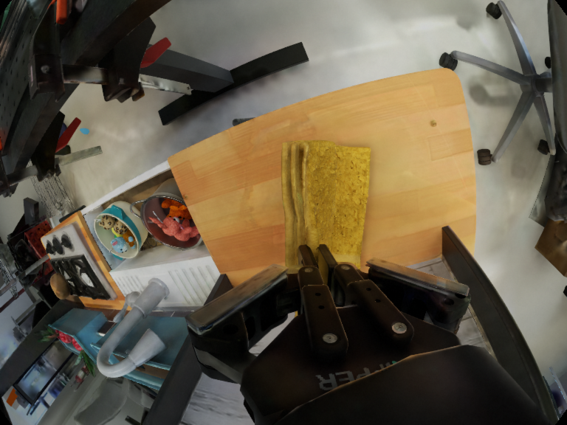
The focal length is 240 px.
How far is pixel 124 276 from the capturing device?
0.436 meters

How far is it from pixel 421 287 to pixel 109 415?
6.431ft

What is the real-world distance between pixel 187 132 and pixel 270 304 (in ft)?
3.050

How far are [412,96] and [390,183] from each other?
0.354 feet

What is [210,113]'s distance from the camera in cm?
83.0

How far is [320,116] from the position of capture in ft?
0.820

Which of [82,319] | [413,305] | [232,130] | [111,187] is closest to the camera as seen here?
[413,305]

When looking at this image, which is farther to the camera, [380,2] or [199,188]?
[380,2]

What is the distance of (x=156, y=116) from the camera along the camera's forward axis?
2.843 ft

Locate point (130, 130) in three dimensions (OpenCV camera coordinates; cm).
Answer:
(-72.1, -38.7, 91.2)

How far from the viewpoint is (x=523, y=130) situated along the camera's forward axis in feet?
1.954

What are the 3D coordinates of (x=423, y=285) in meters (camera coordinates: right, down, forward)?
(0.068, 0.036, 0.099)

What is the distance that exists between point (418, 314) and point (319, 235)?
0.138m

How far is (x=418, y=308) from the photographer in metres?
0.105

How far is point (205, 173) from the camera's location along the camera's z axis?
302 millimetres

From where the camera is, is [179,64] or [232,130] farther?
[179,64]

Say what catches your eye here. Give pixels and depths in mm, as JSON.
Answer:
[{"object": "pink plushie", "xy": [169, 222], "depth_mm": 384}, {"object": "kitchen tap", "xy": [139, 353], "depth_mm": 239}, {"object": "blue orange plushie", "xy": [118, 244], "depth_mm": 423}]

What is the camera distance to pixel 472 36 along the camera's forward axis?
0.515m
